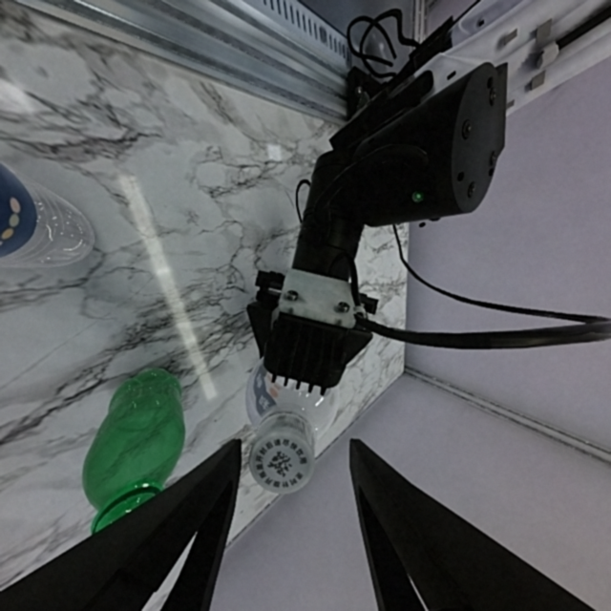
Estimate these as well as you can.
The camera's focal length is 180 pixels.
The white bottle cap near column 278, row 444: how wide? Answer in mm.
28 millimetres

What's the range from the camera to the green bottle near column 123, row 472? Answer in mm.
117 millimetres

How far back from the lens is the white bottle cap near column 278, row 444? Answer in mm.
77 millimetres

